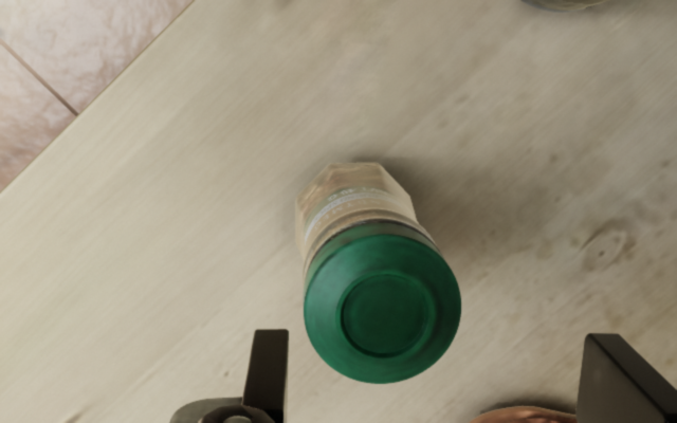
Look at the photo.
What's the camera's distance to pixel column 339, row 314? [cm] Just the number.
19.0
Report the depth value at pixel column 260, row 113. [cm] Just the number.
29.4
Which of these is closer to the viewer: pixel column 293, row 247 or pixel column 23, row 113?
pixel column 293, row 247
